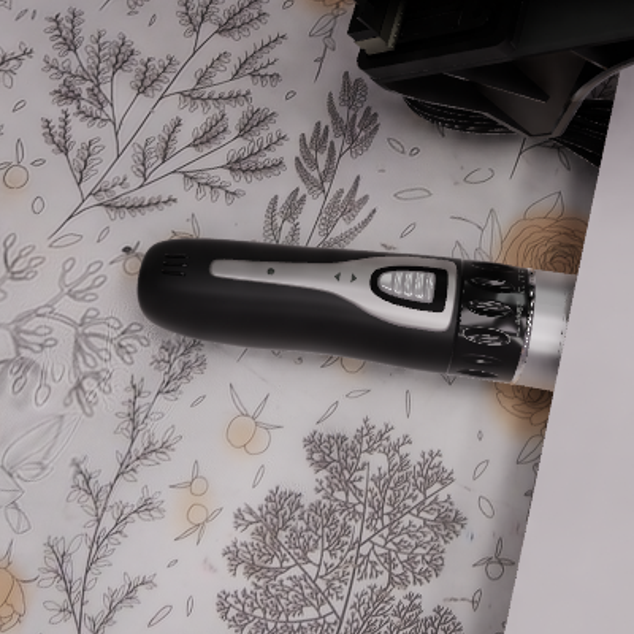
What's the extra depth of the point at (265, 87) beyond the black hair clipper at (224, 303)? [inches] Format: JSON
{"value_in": 2.2}
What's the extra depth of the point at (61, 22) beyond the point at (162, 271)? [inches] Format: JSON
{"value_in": 2.5}
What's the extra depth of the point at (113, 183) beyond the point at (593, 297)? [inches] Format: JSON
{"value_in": 2.5}
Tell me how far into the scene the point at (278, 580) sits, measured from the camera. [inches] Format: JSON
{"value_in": 12.5}
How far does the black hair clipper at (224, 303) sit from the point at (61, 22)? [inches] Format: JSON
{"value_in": 5.6}
